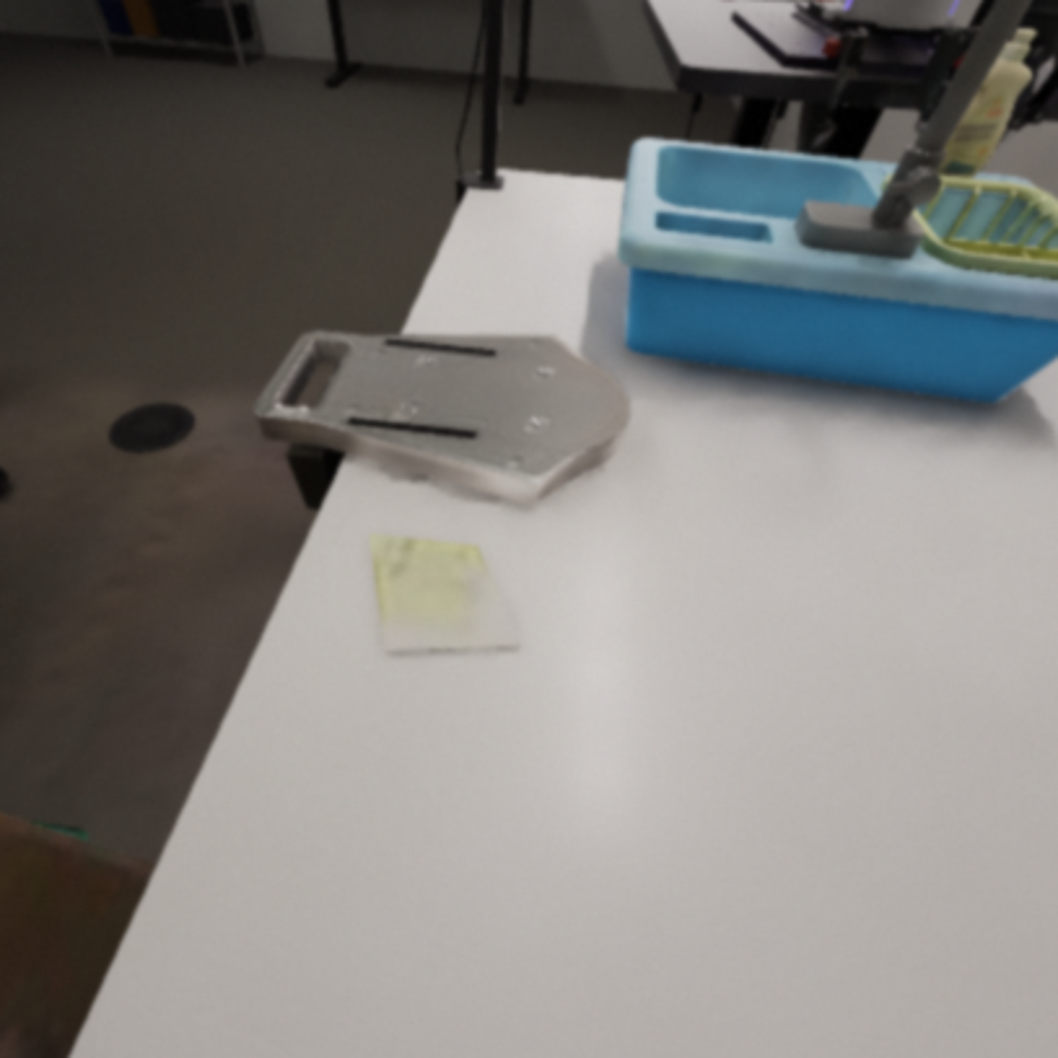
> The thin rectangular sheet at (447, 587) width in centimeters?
I'd estimate 7.3 cm.
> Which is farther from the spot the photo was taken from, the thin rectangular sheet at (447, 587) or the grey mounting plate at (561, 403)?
The more distant is the grey mounting plate.
